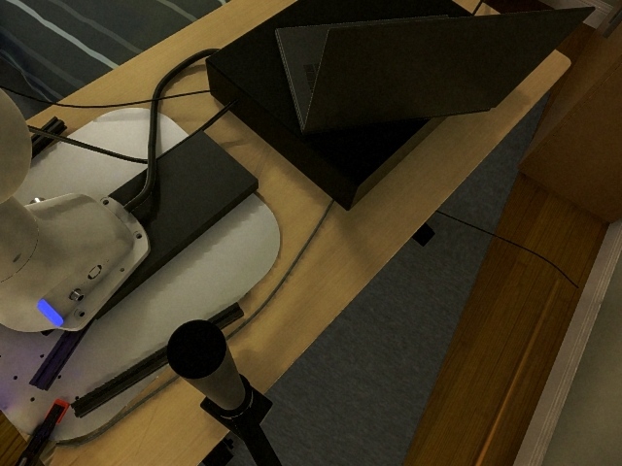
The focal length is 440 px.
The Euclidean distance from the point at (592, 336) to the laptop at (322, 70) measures 1.468 m.
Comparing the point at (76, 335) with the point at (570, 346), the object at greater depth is the point at (570, 346).
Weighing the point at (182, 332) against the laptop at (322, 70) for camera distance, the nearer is the point at (182, 332).
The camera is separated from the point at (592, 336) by 1.503 m.
